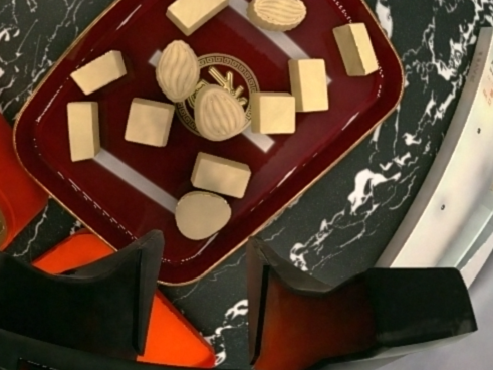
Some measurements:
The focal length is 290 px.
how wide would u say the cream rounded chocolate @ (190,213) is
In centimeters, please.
3.4 cm
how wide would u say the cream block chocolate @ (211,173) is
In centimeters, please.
2.2 cm
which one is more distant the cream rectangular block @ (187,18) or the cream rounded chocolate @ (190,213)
the cream rounded chocolate
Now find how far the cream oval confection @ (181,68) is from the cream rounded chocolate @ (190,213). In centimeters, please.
9.0 cm
